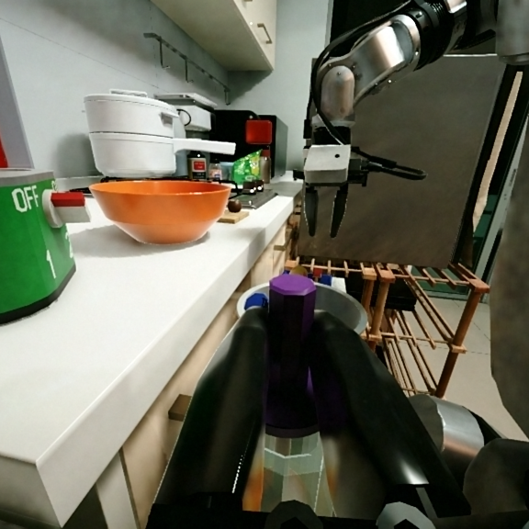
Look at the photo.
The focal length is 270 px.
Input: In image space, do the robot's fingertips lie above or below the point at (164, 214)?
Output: Below
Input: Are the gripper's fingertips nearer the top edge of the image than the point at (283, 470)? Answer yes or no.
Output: Yes
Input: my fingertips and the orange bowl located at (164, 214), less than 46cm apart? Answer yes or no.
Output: Yes
